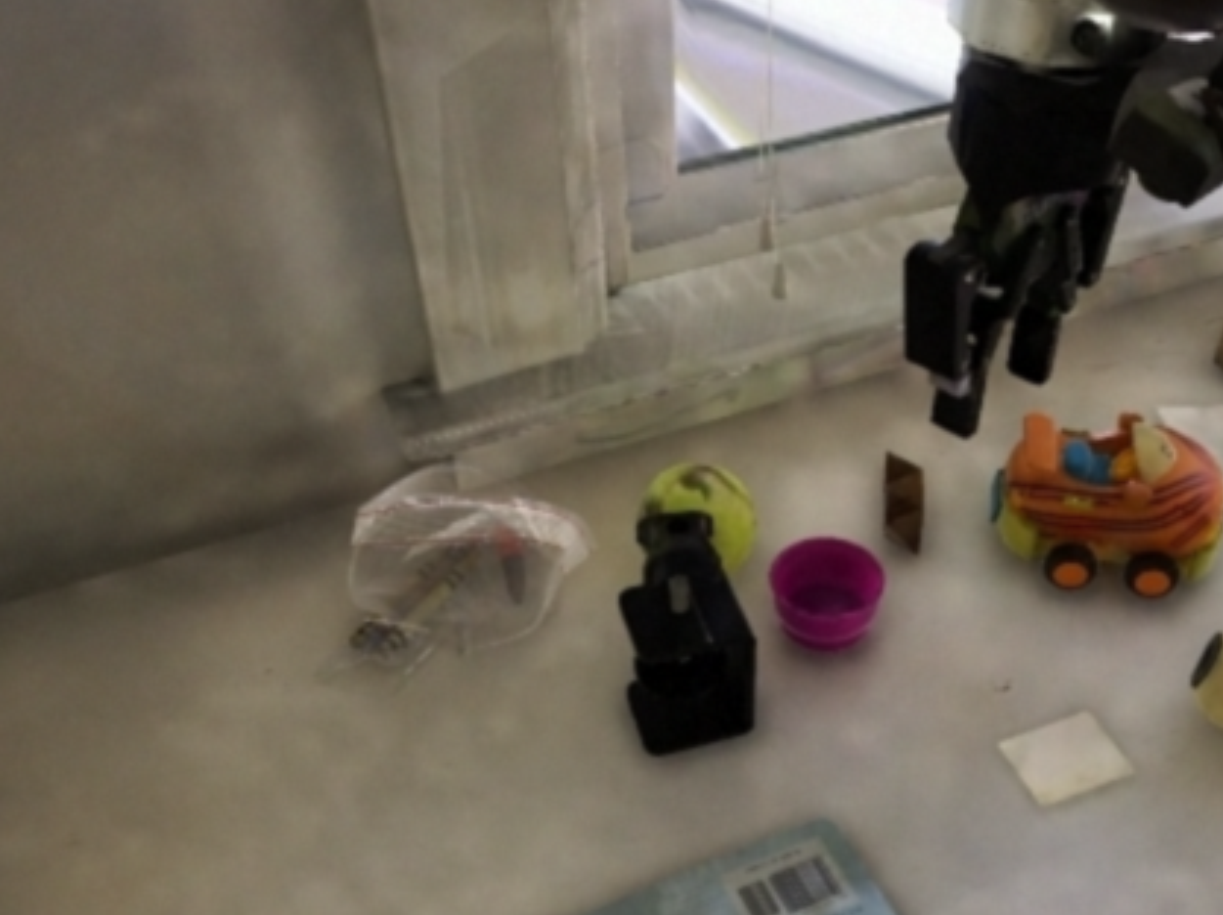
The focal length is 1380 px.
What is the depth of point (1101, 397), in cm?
85.6
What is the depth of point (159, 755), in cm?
65.7
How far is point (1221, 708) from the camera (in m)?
0.635
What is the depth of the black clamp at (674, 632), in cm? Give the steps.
True size ≈ 5.4 cm
Opposite edges: (630, 637), (750, 626)
Size in the image = √((750 - 630)² + (637 - 626)²) = 121 px
Depth = focal length · true size / size in the image = 1380 · 5.4 / 121 = 61.6 cm
